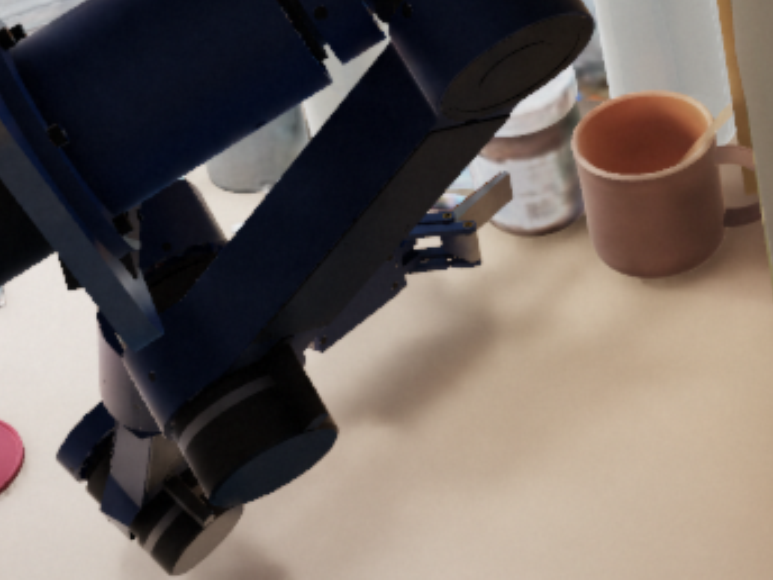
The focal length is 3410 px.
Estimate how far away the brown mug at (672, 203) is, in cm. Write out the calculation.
True size ~ 12.5 cm
Opposite edges: (649, 90), (687, 271)
Size in pixels = sqrt((687 - 649)**2 + (271 - 90)**2) = 185 px
Distance from the camera = focal length * true size / size in pixels = 3410 * 12.5 / 185 = 230.4 cm
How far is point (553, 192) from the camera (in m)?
2.306
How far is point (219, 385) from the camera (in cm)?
169.7
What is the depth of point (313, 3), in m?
1.548
